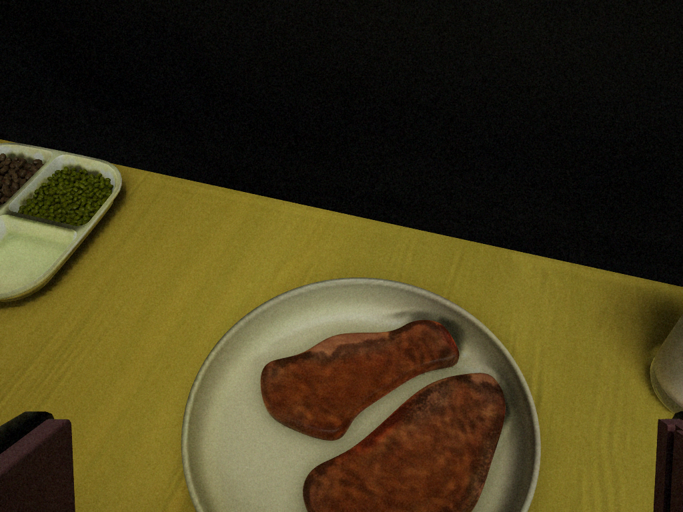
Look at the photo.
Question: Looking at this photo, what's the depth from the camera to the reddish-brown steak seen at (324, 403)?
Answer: 36.7 cm

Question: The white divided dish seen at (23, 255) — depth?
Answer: 47.6 cm

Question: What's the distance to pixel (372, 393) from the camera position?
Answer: 37.1 cm

